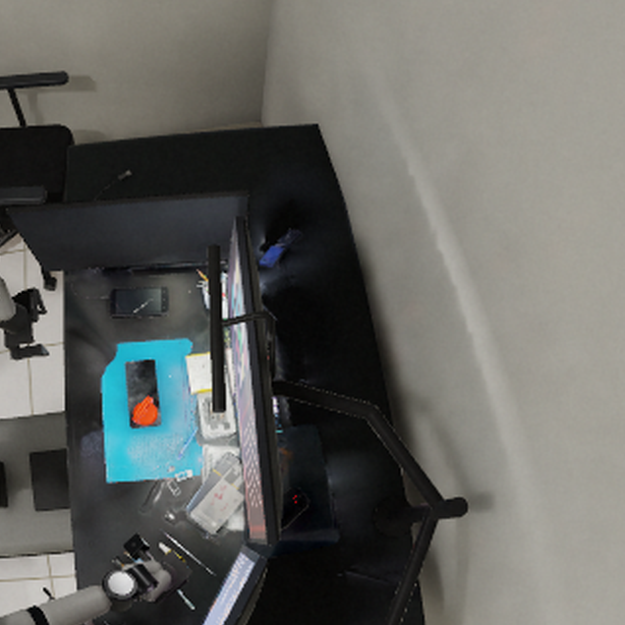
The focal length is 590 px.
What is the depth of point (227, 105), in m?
2.439
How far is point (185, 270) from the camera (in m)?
1.485
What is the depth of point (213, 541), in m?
1.221
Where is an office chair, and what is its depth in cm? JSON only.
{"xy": [2, 160], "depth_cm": 200.2}
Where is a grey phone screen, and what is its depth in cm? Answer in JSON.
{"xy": [207, 511], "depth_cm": 123.1}
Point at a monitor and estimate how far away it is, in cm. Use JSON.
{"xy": [244, 596], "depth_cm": 80.9}
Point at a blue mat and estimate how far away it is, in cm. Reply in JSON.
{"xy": [144, 447], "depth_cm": 130.7}
